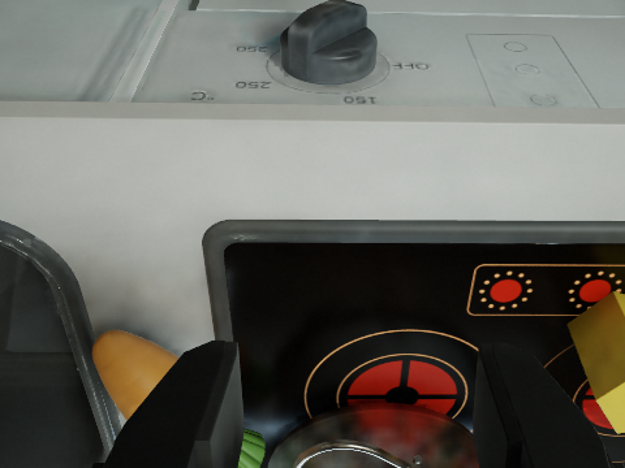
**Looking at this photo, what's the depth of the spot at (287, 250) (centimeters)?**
26.4 centimeters

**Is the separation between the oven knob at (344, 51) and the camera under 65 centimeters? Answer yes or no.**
Yes

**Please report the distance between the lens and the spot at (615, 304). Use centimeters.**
27.0 centimeters

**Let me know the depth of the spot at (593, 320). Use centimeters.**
27.6 centimeters

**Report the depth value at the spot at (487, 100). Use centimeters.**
26.6 centimeters

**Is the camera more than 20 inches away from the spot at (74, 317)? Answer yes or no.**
No

